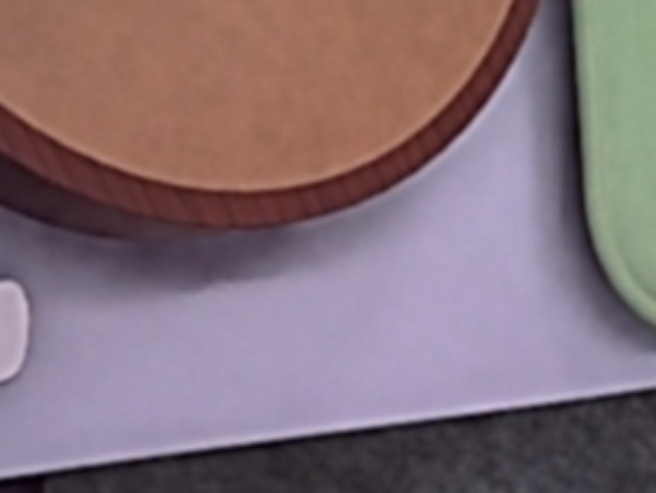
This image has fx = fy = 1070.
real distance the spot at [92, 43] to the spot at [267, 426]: 0.088m
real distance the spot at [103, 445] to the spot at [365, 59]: 0.084m
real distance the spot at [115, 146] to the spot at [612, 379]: 0.149m
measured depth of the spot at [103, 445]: 0.196m
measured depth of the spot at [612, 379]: 0.262m
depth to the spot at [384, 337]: 0.230m
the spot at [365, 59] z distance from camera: 0.187m
